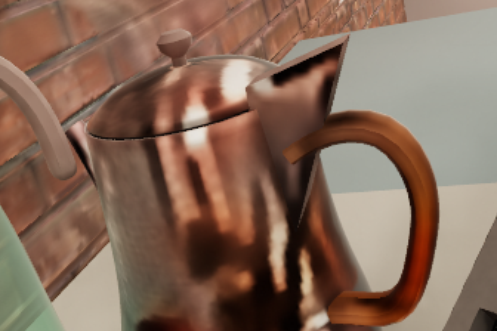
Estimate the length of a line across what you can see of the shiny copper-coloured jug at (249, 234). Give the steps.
True size ≈ 17.4 cm
Edges: (115, 269), (437, 187)
Size in the image = √((437 − 115)² + (269 − 187)²) = 332 px
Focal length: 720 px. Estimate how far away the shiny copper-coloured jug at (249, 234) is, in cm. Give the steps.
Distance = focal length × true size / size in the image = 720 × 17.4 / 332 = 37.7 cm
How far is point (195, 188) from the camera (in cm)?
35.1
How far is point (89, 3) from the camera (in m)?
0.748
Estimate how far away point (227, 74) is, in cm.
36.9
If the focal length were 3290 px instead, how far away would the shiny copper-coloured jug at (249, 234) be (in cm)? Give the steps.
Distance = focal length × true size / size in the image = 3290 × 17.4 / 332 = 172.4 cm
